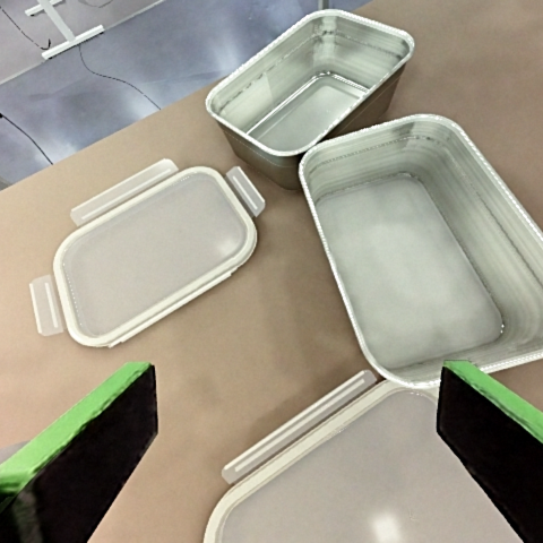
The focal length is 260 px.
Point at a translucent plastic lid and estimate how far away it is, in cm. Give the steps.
Pixel: (183, 252)
Edges: (35, 314), (249, 181)
Span in pixels = √((249 - 35)² + (314 - 181)²) = 252 px
Actual span ≈ 23.1 cm
Depth = focal length · actual span / span in pixels = 260 · 23.1 / 252 = 23.8 cm
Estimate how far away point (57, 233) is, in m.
0.285
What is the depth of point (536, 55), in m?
0.292
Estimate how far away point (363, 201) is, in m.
0.248
